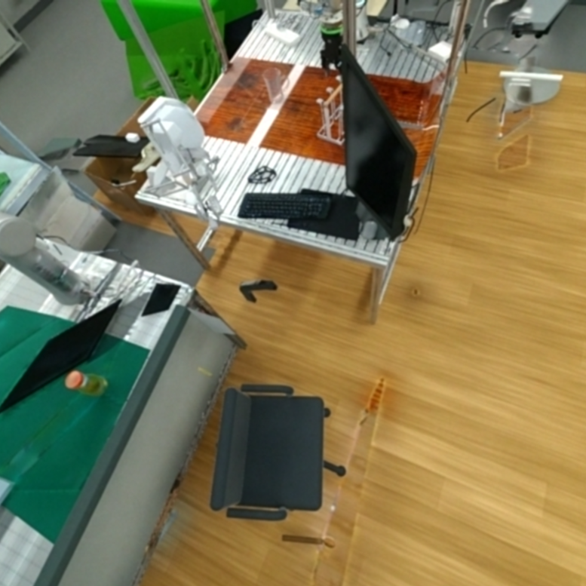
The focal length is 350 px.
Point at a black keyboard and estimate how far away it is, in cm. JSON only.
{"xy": [253, 200], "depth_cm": 149.7}
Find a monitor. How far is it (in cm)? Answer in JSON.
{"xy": [376, 133], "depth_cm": 101.6}
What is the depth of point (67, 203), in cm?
215.8
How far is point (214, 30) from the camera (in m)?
1.745
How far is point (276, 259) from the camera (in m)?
2.269
